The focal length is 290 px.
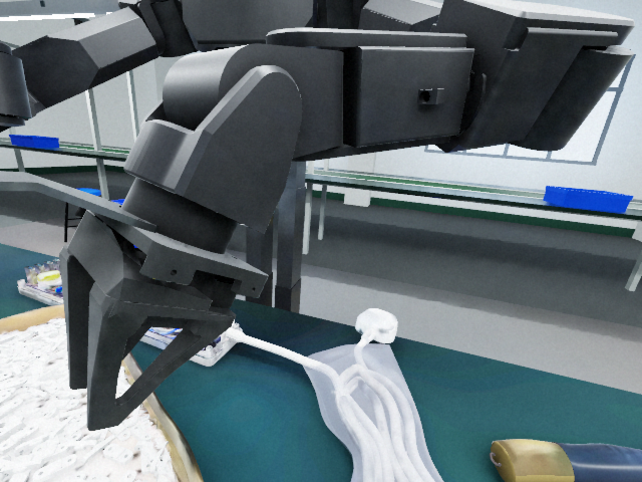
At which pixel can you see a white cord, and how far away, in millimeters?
(311, 363), 294 millimeters

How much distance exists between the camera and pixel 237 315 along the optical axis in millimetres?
405

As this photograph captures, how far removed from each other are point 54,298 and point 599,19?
64.7 cm

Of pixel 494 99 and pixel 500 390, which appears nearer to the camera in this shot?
pixel 494 99

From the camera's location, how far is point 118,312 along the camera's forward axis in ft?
0.375

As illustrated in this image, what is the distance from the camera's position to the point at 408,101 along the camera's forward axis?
20.9 cm

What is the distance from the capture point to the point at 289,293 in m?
0.807

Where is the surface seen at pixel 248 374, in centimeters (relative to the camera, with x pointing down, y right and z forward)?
(14.1, -7.7, 30.6)

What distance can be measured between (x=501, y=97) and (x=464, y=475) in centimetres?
29.4

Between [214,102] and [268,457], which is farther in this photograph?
[268,457]

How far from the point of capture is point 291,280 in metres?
0.796

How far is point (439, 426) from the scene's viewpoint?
10.42 inches

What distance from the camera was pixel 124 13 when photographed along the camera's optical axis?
52.9cm

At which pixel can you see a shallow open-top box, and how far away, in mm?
(174,431), 209 mm

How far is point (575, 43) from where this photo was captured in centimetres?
21.6

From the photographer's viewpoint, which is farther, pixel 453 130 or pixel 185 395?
pixel 185 395

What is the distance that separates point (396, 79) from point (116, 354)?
22.5 cm

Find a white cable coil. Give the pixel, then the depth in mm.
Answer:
(388,434), 224 mm

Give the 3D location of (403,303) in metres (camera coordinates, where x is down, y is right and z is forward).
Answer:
(0.426, 0.562, 1.965)

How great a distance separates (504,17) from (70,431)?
418 millimetres
